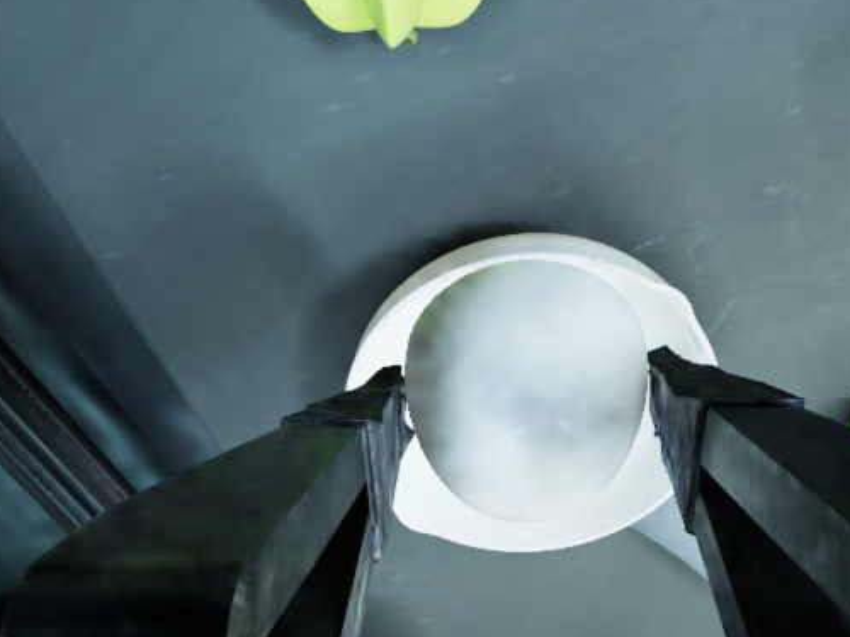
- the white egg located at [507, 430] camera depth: 124 mm
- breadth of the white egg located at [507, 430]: 37 mm
